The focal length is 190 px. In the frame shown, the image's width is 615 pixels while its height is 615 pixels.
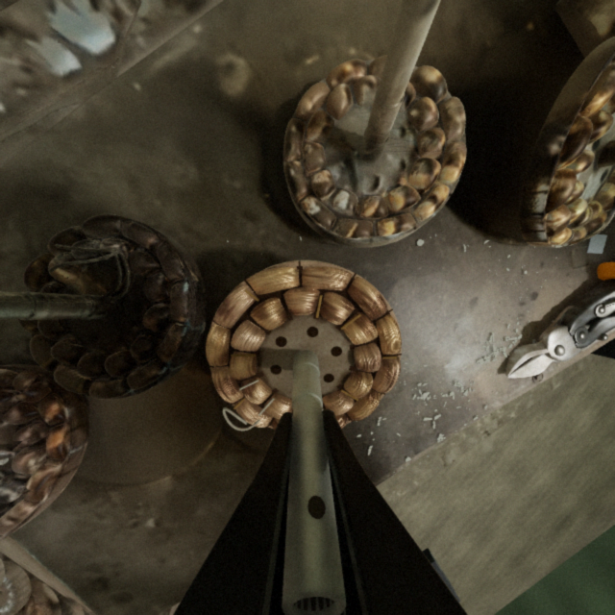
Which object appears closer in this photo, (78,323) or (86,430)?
(78,323)

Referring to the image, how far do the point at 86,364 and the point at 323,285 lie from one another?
184 millimetres

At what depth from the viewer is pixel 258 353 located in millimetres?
134

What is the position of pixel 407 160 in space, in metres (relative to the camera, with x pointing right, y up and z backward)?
(0.079, 0.116, -0.147)

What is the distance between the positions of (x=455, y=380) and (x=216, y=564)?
26.5cm

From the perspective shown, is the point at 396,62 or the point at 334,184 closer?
the point at 396,62

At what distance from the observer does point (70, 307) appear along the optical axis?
0.119 metres

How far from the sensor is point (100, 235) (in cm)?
14.6

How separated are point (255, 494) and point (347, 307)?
94 millimetres

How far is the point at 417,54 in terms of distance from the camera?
0.281 feet

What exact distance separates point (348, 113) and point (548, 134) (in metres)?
0.145

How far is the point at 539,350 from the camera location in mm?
207

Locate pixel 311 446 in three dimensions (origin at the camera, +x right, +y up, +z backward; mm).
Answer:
(2, -52, -70)

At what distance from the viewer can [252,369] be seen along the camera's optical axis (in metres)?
0.132

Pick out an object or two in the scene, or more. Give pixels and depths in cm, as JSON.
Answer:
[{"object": "copper wound stator", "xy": [266, 332], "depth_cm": 13.0}]

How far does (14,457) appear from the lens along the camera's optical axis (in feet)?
0.494

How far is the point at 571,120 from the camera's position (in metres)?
0.125

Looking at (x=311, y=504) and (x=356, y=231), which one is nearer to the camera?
(x=311, y=504)
